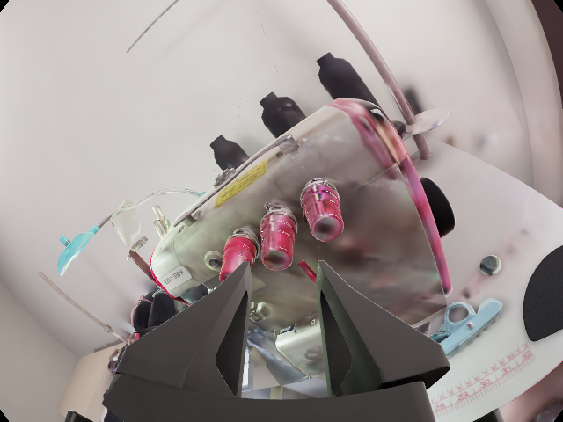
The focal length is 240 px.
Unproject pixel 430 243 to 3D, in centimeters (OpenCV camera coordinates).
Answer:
(13.0, 2.9, 17.8)

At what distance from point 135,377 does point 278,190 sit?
141 millimetres

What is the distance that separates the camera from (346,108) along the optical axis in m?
0.162

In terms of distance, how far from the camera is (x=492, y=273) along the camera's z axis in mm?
199

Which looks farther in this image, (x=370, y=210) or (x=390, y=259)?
(x=390, y=259)

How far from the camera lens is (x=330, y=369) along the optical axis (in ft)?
0.266

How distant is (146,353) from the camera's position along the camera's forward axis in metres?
0.042

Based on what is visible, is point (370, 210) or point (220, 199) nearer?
point (370, 210)

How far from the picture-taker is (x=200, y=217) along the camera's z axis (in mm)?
196

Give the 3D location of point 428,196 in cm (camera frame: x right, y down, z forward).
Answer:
(15.0, -1.5, 20.9)

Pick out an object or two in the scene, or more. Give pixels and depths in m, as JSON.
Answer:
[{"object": "light blue scissors", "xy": [465, 332], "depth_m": 0.171}, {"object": "small round metal disc", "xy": [489, 263], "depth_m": 0.210}, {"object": "turquoise curved fixture", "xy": [70, 250], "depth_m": 0.191}]

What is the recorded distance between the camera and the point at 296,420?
0.032 meters

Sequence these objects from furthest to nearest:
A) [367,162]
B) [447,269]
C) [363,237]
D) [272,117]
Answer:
[272,117] → [447,269] → [363,237] → [367,162]

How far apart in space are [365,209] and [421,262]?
0.086 metres

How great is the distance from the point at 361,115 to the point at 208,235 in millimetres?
146

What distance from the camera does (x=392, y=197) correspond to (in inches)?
6.22

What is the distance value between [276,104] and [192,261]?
30.7 centimetres

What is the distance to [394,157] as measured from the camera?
14.6cm
